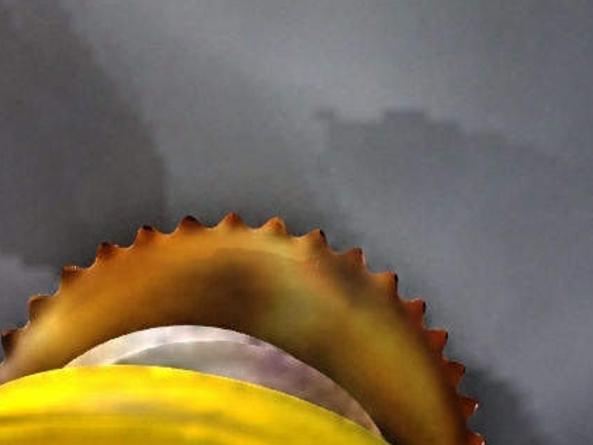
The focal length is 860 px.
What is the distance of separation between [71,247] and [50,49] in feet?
0.106

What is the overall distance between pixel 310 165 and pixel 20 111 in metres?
0.048

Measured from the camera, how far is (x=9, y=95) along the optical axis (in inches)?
5.52

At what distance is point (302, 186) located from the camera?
14.2 cm

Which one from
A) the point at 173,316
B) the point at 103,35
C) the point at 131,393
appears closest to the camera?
the point at 131,393

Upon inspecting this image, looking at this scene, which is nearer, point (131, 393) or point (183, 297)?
point (131, 393)

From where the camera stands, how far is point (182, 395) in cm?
7.5

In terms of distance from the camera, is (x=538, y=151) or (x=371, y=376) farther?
(x=538, y=151)

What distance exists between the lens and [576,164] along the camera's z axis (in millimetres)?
143

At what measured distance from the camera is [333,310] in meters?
0.105

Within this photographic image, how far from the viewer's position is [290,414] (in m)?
0.076

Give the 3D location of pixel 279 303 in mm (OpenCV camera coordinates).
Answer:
(-2, 10, 104)

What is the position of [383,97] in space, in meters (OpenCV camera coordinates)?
(0.014, -0.020, 0.141)

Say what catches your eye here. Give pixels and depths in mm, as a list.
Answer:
- cupcake (206, 400): 75 mm

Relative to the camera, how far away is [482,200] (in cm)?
14.3

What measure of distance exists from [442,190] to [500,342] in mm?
28

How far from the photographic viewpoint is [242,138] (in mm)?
142
